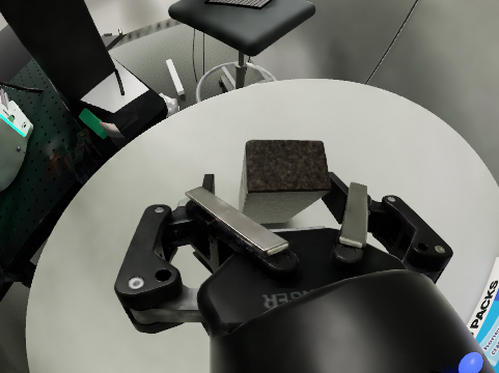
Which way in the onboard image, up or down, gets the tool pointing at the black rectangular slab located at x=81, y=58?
Up
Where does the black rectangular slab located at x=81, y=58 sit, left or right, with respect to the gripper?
Left
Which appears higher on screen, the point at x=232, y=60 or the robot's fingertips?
The point at x=232, y=60
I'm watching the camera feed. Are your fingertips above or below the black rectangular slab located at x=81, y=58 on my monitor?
Below
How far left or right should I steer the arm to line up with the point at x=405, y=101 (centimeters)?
Right 26.7 centimetres
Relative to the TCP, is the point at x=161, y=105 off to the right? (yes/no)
No
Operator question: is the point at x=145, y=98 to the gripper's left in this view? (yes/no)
Yes
